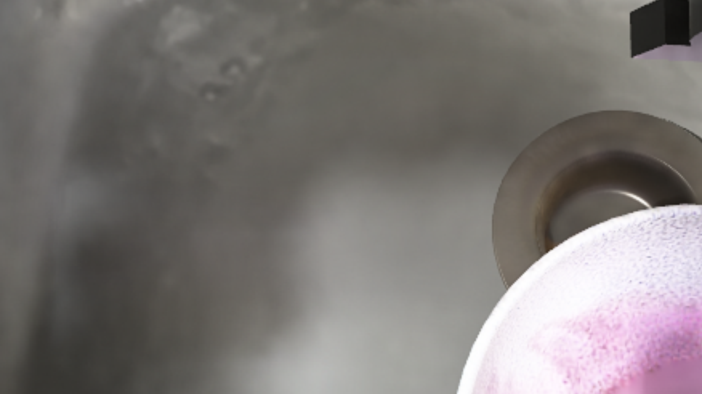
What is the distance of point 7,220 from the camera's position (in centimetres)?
30.2

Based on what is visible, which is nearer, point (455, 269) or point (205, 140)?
point (455, 269)

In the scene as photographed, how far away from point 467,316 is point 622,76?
9.8 centimetres

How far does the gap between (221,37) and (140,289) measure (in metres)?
0.09

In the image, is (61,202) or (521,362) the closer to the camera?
(521,362)

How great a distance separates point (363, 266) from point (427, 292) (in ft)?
0.07

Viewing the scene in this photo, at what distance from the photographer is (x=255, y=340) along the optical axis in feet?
0.94

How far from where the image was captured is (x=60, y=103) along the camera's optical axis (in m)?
0.32

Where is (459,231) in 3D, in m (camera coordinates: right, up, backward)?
(0.035, -0.011, -0.294)

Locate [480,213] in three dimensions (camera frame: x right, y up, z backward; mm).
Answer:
(42, -5, -295)

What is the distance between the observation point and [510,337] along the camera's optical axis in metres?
0.24

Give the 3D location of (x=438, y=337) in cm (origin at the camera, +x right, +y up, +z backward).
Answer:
(2.7, -4.4, -28.3)

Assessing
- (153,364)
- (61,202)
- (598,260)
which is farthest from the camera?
(61,202)

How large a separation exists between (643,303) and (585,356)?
0.02m

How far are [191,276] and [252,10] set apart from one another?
0.10 metres

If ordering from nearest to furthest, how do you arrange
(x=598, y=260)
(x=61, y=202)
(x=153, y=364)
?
(x=598, y=260)
(x=153, y=364)
(x=61, y=202)

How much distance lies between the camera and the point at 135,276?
298 mm

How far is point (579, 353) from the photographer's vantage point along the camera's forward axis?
0.26 meters

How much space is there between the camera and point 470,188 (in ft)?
0.98

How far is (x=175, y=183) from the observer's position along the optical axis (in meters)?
0.31

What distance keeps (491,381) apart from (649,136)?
0.11 metres

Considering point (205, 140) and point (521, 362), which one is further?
point (205, 140)

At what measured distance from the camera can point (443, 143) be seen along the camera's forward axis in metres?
0.30
